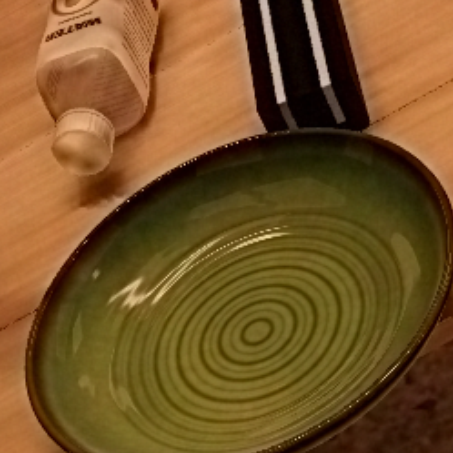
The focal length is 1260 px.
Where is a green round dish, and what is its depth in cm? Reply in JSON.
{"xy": [166, 308], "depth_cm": 60.4}
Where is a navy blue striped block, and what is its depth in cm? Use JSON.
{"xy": [319, 71], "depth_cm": 63.8}
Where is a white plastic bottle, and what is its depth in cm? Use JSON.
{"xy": [84, 68], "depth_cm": 69.0}
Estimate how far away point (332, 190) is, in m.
0.598
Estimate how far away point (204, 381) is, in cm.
56.3
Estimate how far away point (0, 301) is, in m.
0.672
